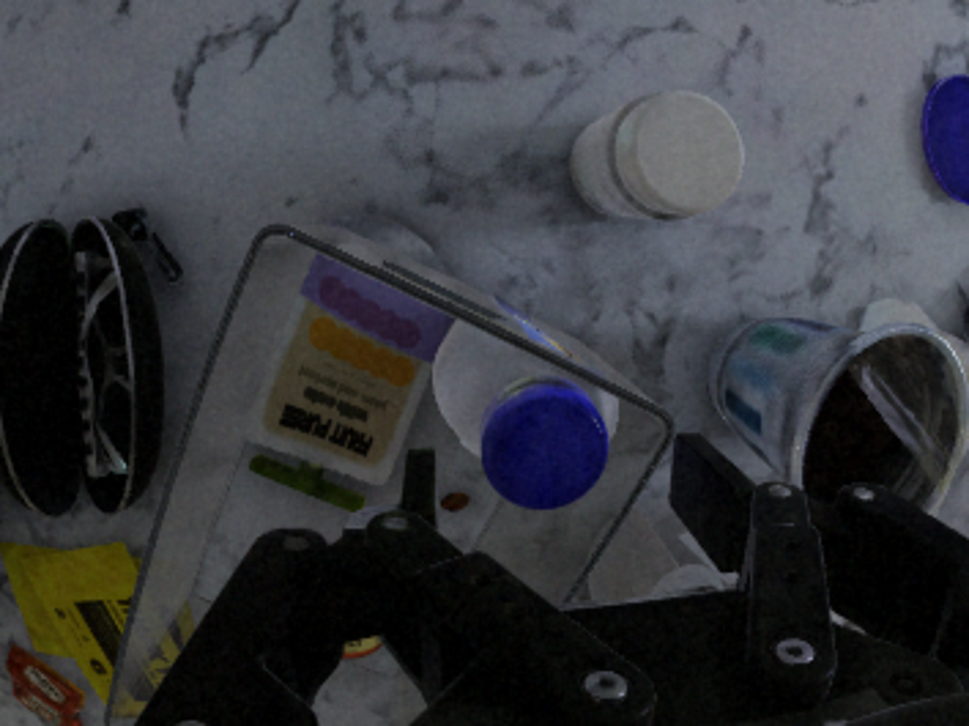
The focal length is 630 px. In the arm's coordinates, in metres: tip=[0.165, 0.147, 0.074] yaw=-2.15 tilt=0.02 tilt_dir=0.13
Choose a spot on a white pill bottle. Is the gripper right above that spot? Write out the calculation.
White pill bottle: pixel (598, 179)
Going straight down, the gripper lands at: (543, 446)
Error right in the image ≈ 0.040 m
Error up in the image ≈ 0.082 m
Image right, in the arm's axes = (cos(yaw), sin(yaw)) = (cos(-2.15), sin(-2.15)) = (-0.547, -0.837)
Image up, in the arm's axes = (-sin(yaw), cos(yaw)) = (0.837, -0.547)
Move = error right × image right + error up × image up = 0.040 × (-0.547, -0.837) + 0.082 × (0.837, -0.547) = (0.047, -0.078) m
Target = tip + move = (0.165, 0.147) + (0.047, -0.078) = (0.212, 0.069) m
Length of the move = √(0.047² + (-0.078)²) = 0.091 m
Lined up (within 0.02 m)? 0.091 ≥ 0.02, so no
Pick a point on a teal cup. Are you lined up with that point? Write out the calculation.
Teal cup: pixel (765, 379)
Going straight down, the gripper lands at: (543, 446)
Error right in the image ≈ 0.114 m
Error up in the image ≈ -0.004 m
Image right, in the arm's axes = (cos(yaw), sin(yaw)) = (cos(-2.15), sin(-2.15)) = (-0.547, -0.837)
Image up, in the arm's axes = (-sin(yaw), cos(yaw)) = (0.837, -0.547)
Move = error right × image right + error up × image up = 0.114 × (-0.547, -0.837) + (-0.004) × (0.837, -0.547) = (-0.066, -0.093) m
Target = tip + move = (0.165, 0.147) + (-0.066, -0.093) = (0.099, 0.054) m
Length of the move = √((-0.066)² + (-0.093)²) = 0.114 m
Lined up (within 0.02 m)? 0.114 ≥ 0.02, so no
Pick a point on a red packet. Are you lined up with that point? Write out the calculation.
Red packet: pixel (53, 683)
Going straight down, the gripper lands at: (543, 446)
Error right in the image ≈ -0.341 m
Error up in the image ≈ -0.247 m
Image right, in the arm's axes = (cos(yaw), sin(yaw)) = (cos(-2.15), sin(-2.15)) = (-0.547, -0.837)
Image up, in the arm's axes = (-sin(yaw), cos(yaw)) = (0.837, -0.547)
Move = error right × image right + error up × image up = -0.341 × (-0.547, -0.837) + (-0.247) × (0.837, -0.547) = (-0.020, 0.421) m
Target = tip + move = (0.165, 0.147) + (-0.020, 0.421) = (0.145, 0.568) m
Length of the move = √((-0.020)² + 0.421²) = 0.421 m
Lined up (within 0.02 m)? 0.421 ≥ 0.02, so no
